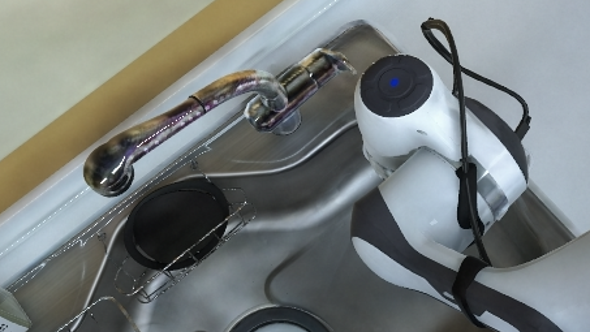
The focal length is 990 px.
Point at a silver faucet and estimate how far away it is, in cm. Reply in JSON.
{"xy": [295, 90], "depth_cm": 134.0}
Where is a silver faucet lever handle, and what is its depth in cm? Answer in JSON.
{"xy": [322, 64], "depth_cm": 134.3}
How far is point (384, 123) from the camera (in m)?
0.91
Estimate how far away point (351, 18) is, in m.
1.46
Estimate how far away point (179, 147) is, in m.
1.44
